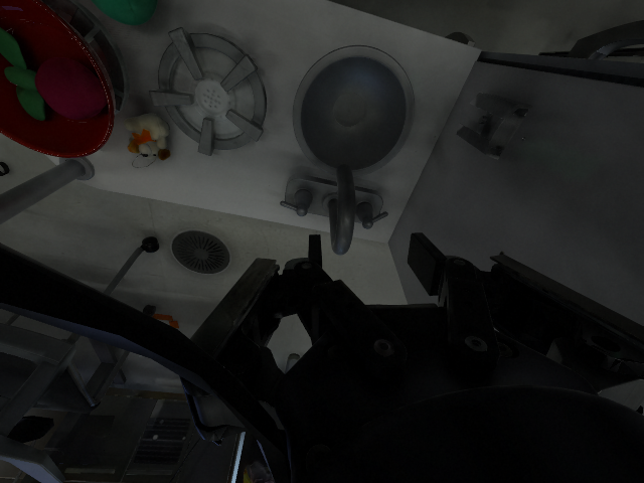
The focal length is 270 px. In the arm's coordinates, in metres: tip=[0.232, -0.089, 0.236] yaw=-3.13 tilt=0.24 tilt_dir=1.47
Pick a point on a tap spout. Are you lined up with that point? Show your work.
Tap spout: at (345, 216)
Where the gripper would land: (337, 121)
Error right in the image ≈ -0.002 m
Error up in the image ≈ -0.037 m
Image right, in the arm's axes = (cos(yaw), sin(yaw)) = (cos(-3.13), sin(-3.13)) = (-1.000, -0.012)
Image up, in the arm's axes = (-sin(yaw), cos(yaw)) = (0.012, -1.000)
Move = error right × image right + error up × image up = -0.002 × (-1.000, -0.012) + (-0.037) × (0.012, -1.000) = (0.002, 0.037) m
Target = tip + move = (0.232, -0.089) + (0.002, 0.037) = (0.234, -0.052) m
Distance to move = √(0.002² + 0.037²) = 0.037 m
Lined up (within 0.02 m)? 0.037 ≥ 0.02, so no
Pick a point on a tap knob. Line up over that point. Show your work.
Tap knob: at (367, 217)
Where the gripper would land: (337, 121)
Error right in the image ≈ 0.043 m
Error up in the image ≈ -0.106 m
Image right, in the arm's axes = (cos(yaw), sin(yaw)) = (cos(-3.13), sin(-3.13)) = (-1.000, -0.012)
Image up, in the arm's axes = (-sin(yaw), cos(yaw)) = (0.012, -1.000)
Move = error right × image right + error up × image up = 0.043 × (-1.000, -0.012) + (-0.106) × (0.012, -1.000) = (-0.044, 0.105) m
Target = tip + move = (0.232, -0.089) + (-0.044, 0.105) = (0.188, 0.016) m
Distance to move = √((-0.044)² + 0.105²) = 0.114 m
Lined up to begin with (within 0.02 m)? 0.114 ≥ 0.02, so no
